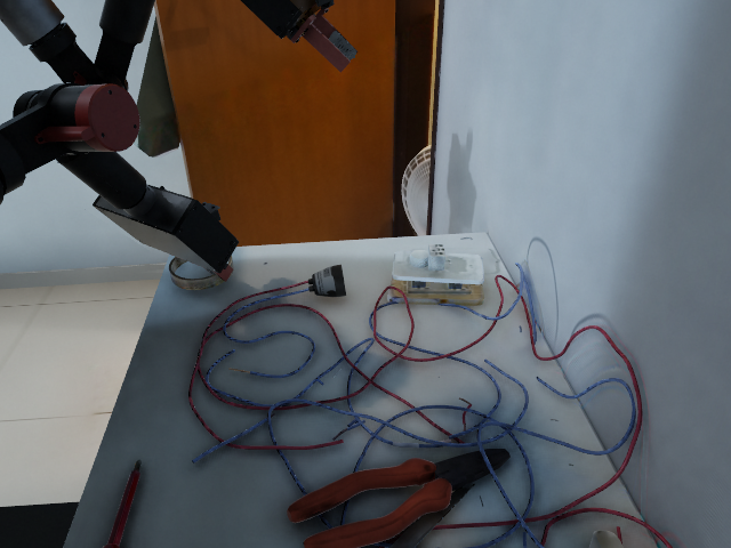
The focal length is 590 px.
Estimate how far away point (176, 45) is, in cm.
146.9
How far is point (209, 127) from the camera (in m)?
1.607
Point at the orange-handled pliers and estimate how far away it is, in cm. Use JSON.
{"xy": [466, 467], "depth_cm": 50.4}
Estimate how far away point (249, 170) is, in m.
1.723
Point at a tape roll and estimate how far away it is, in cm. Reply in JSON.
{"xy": [215, 282], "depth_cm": 76.4}
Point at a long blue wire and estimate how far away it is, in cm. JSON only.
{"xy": [505, 536], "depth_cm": 45.6}
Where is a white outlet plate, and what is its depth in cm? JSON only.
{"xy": [468, 266], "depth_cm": 72.9}
